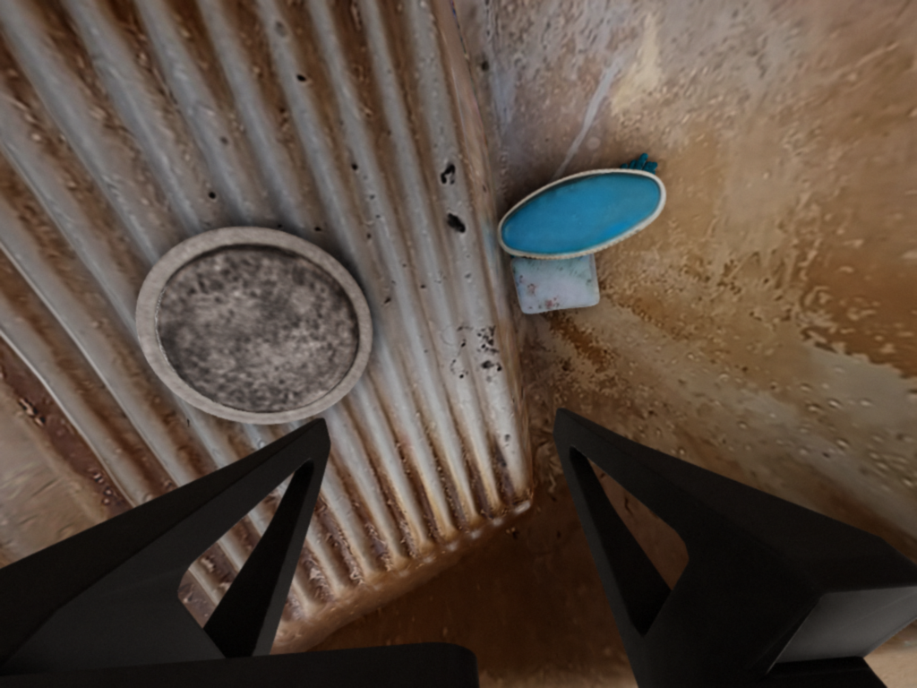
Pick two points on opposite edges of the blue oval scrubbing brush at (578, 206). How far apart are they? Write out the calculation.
Physical size ≈ 6.4 cm
Edges: (569, 176), (593, 252)
Size in the image = √((593 - 569)² + (252 - 176)²) = 80 px
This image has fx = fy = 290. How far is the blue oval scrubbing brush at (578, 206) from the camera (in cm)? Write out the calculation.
Depth = focal length × physical size / size in the image = 290 × 6.4 / 80 = 23.2 cm
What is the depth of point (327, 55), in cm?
13.0
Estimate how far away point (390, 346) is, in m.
0.175
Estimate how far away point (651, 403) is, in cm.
27.0
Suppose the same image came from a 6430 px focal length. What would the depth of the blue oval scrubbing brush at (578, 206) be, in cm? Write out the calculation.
Depth = focal length × physical size / size in the image = 6430 × 6.4 / 80 = 514.4 cm
